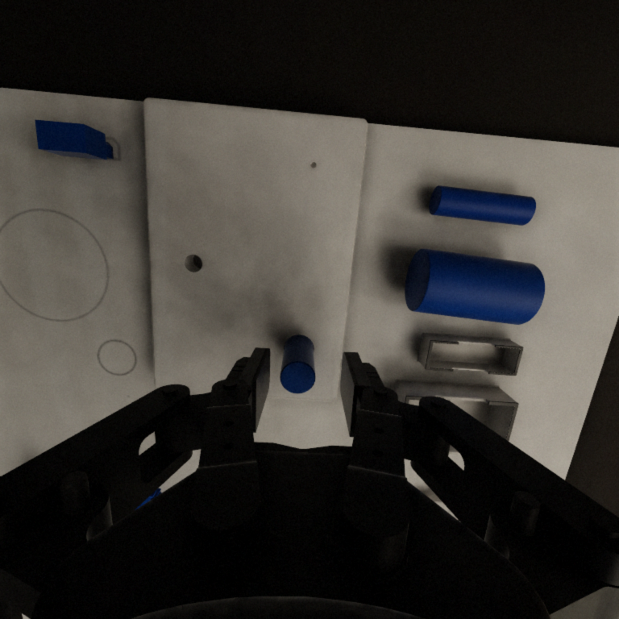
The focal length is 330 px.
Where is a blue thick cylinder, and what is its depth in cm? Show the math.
Position in the image: (493, 287)
Endpoints: (470, 319), (479, 256)
Size in the image = √((479 - 470)² + (319 - 256)²) = 64 px
True size ≈ 3.2 cm
Depth = focal length · true size / size in the image = 330 · 3.2 / 64 = 16.5 cm
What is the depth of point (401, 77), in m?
0.17
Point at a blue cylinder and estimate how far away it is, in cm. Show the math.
Position in the image: (292, 378)
Endpoints: (282, 363), (314, 363)
Size in the image = 314 - 282 = 32 px
True size ≈ 1.5 cm
Depth = focal length · true size / size in the image = 330 · 1.5 / 32 = 15.5 cm
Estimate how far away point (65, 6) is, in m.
0.16
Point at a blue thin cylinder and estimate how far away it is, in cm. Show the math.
Position in the image: (501, 207)
Endpoints: (430, 199), (535, 212)
Size in the image = √((535 - 430)² + (212 - 199)²) = 106 px
True size ≈ 5.2 cm
Depth = focal length · true size / size in the image = 330 · 5.2 / 106 = 16.2 cm
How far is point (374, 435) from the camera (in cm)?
8.3
